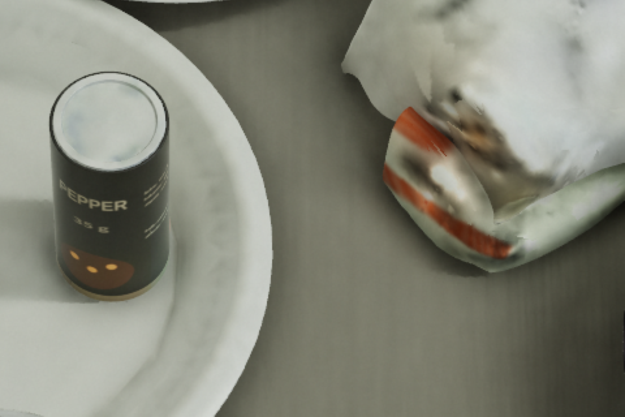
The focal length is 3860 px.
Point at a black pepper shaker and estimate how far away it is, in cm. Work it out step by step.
Pixel: (99, 214)
Opposite edges: (52, 186), (168, 186)
Size in pixels = 168 - 52 = 116 px
Real size ≈ 4.0 cm
Depth = focal length × real size / size in pixels = 3860 × 4.0 / 116 = 133.1 cm
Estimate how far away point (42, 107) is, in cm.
139.4
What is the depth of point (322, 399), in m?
1.33
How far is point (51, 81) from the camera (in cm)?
139.6
